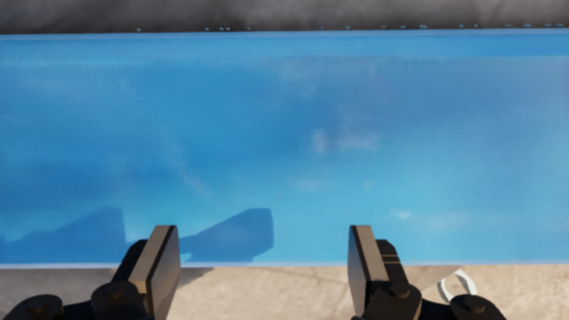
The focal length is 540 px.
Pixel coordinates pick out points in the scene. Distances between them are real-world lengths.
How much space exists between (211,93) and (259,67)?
0.02 meters

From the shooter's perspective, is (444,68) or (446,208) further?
(446,208)

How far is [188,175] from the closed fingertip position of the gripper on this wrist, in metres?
0.06

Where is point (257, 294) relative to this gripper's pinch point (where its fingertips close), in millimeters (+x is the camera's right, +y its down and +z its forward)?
(-7, 41, 103)

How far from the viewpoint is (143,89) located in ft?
0.73

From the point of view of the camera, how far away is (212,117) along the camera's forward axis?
0.23 m

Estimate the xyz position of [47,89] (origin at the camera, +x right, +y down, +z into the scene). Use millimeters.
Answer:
(-98, -29, 222)

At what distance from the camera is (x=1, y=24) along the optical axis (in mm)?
244

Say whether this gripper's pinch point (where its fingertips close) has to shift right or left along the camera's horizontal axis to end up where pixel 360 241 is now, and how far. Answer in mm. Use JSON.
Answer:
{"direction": "right", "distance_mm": 32}

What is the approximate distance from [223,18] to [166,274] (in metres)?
0.12

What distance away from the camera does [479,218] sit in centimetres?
24.1

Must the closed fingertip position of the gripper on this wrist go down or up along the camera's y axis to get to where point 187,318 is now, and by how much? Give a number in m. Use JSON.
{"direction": "down", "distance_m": 0.056}

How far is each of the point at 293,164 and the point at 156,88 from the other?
6.6 cm

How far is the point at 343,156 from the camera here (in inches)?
9.11

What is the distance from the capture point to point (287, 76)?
8.65 inches

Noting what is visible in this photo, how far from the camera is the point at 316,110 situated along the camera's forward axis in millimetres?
225

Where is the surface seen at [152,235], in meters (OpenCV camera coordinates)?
(-0.043, 0.025, 0.176)

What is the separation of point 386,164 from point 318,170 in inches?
1.15

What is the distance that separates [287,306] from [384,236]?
0.263 feet

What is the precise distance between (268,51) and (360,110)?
0.148 ft

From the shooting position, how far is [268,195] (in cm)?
23.7

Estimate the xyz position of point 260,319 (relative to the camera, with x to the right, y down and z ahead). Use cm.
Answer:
(-1.3, 8.8, 29.7)

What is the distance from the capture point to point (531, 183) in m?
0.23
